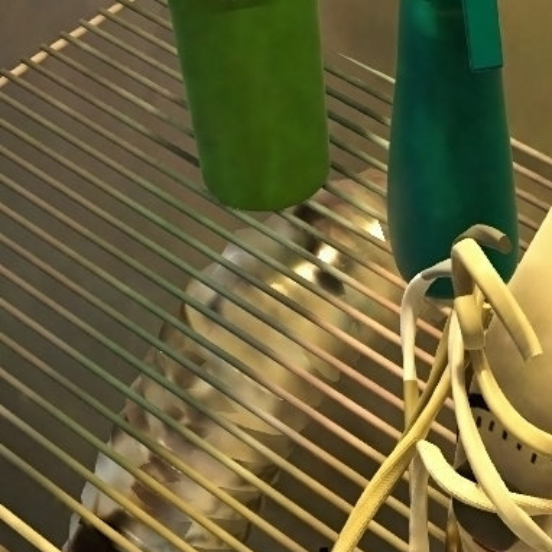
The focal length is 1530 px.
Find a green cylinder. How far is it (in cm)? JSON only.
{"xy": [242, 116], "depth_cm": 67.0}
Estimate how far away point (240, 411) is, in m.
0.78
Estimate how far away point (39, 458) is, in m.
1.56
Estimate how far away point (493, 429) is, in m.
0.43
